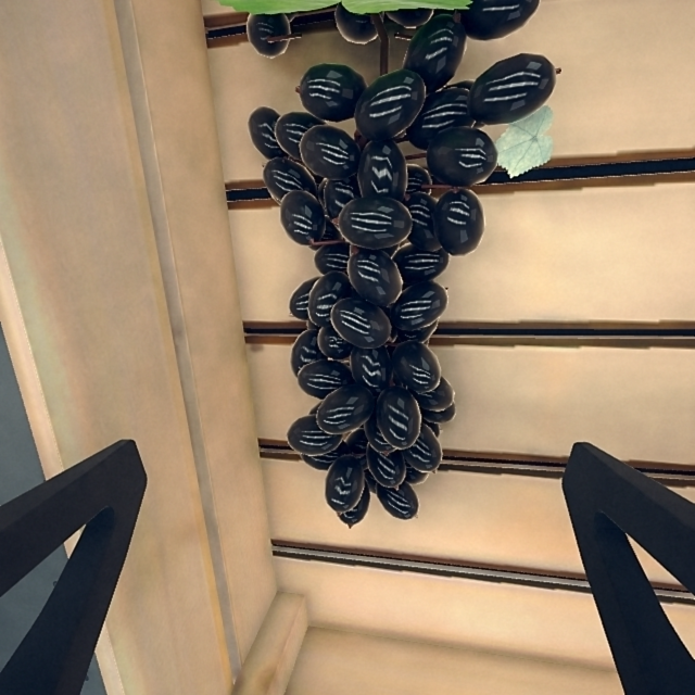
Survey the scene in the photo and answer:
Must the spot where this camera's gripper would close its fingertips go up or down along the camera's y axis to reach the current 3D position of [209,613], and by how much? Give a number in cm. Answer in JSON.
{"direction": "down", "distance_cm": 10.3}

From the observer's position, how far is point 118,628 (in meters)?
0.17

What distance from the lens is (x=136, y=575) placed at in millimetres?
174

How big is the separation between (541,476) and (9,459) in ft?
1.22

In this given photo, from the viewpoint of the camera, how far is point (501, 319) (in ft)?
0.74

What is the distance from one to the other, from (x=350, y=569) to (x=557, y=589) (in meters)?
0.12

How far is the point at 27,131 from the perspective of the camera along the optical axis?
5.04 inches

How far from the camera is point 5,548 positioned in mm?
69

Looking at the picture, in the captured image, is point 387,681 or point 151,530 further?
point 387,681

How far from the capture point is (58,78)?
137 millimetres

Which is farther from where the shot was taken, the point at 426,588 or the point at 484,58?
the point at 426,588

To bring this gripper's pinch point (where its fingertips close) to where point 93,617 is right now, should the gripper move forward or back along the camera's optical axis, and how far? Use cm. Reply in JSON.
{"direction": "back", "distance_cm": 1.7}

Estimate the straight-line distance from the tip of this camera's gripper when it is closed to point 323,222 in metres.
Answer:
0.11

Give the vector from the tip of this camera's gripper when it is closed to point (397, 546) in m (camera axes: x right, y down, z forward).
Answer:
(0.030, 0.095, 0.173)

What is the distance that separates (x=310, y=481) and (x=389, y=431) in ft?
0.39

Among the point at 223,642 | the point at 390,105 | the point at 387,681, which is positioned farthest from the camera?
the point at 387,681

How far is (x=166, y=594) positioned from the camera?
0.632 ft

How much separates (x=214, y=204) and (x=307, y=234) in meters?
0.07

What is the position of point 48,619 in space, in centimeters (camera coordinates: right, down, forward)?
(-5.6, 5.1, 8.7)

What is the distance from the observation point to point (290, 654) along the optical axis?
0.28 m

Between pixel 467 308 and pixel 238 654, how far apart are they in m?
0.23

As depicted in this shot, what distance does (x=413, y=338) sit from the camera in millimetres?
202

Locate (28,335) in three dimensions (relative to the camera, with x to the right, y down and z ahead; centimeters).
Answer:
(-8.9, -0.3, 12.9)

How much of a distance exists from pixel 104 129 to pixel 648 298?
230 millimetres

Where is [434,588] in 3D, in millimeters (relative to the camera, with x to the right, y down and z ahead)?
(54, 148, 285)

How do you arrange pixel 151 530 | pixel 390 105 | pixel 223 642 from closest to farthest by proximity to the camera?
pixel 390 105 < pixel 151 530 < pixel 223 642

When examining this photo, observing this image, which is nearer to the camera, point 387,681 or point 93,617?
point 93,617
